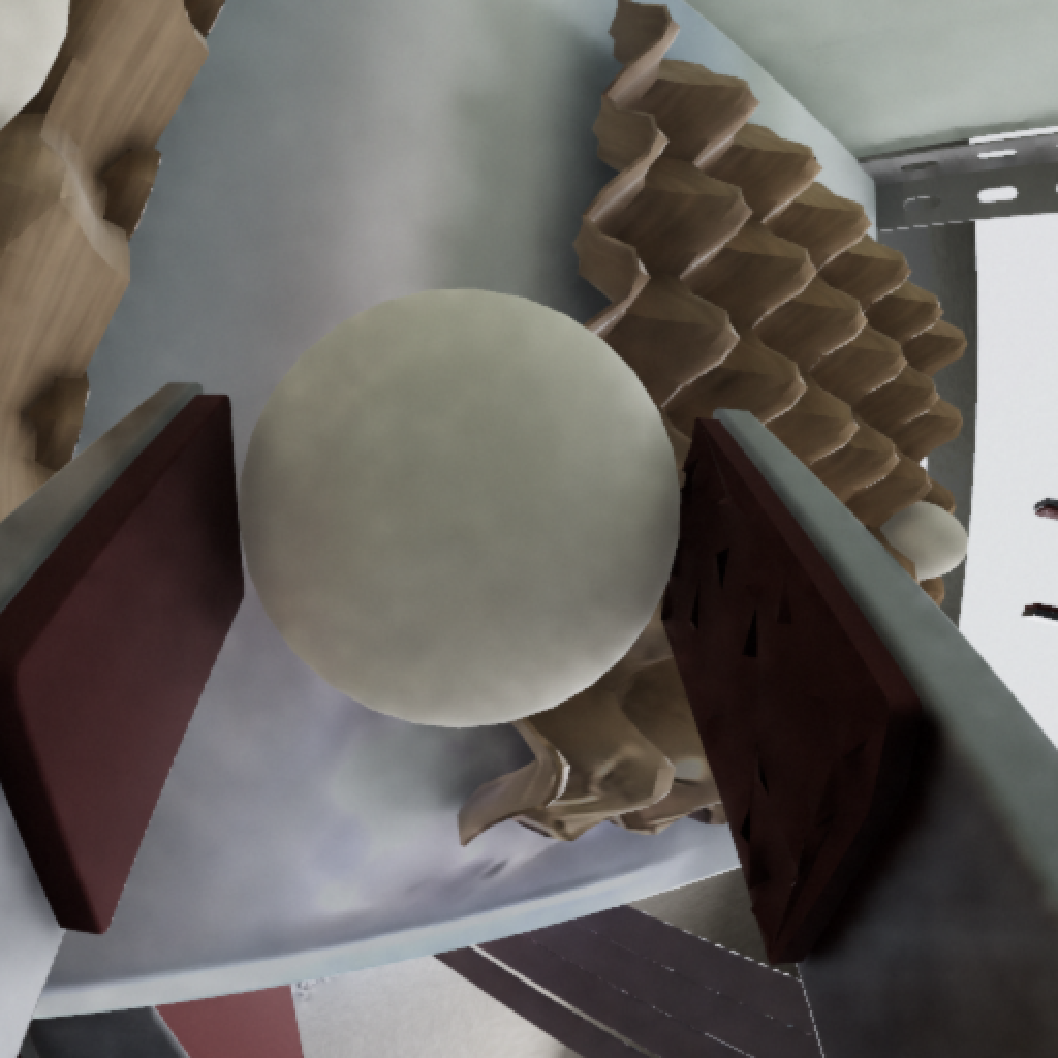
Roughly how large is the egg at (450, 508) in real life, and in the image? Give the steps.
True size: about 3.7 cm
Endpoints: (240, 508), (679, 508)
Apparent size = 679 - 240 = 439 px
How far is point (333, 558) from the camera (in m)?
0.062
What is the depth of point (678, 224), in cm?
26.7
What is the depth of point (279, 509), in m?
0.065
